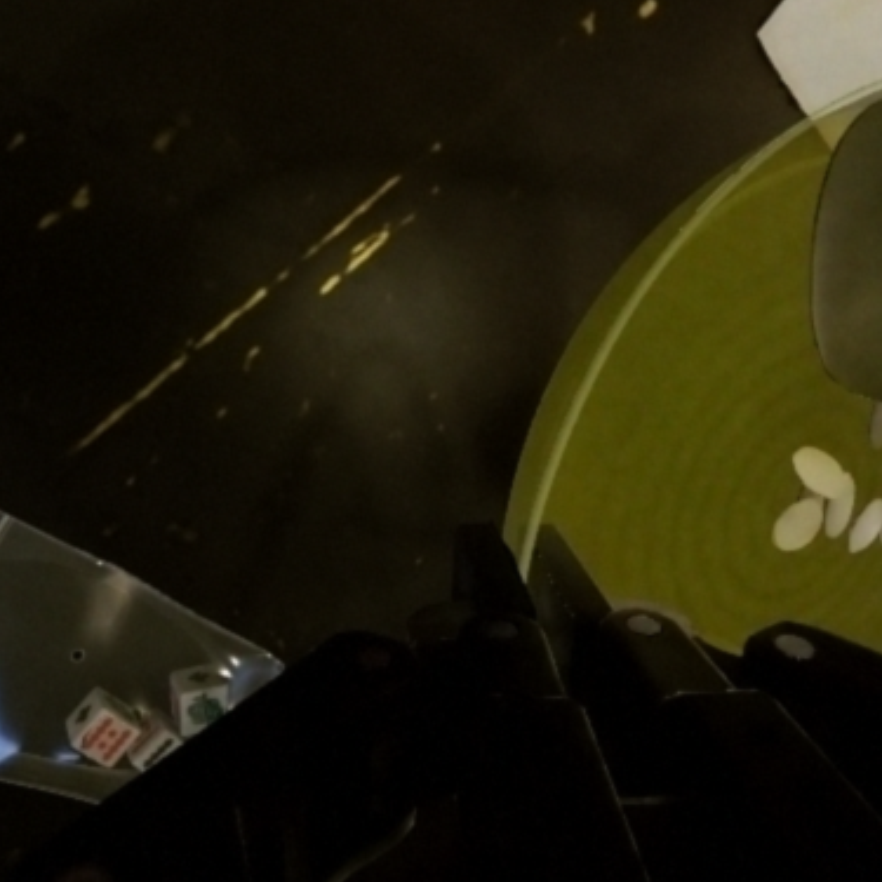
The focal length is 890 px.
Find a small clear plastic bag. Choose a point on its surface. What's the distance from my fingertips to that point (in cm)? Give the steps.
Where the fingertips would meet: at (504, 570), depth ≈ 17.0 cm
Small clear plastic bag: at (24, 600), depth ≈ 26.1 cm
Forward = object depth − fingertip depth = 26.1 − 17.0 = 9.1 cm
Right of the fingertips ≈ -12.4 cm
Down from the fingertips ≈ 2.0 cm
Total distance = √(forward² + right² + down²) = √(9.1² + (-12.4)² + 2.0²) = 15.5 cm
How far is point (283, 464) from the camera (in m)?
0.295
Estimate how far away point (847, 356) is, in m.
0.197
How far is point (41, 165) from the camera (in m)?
0.242
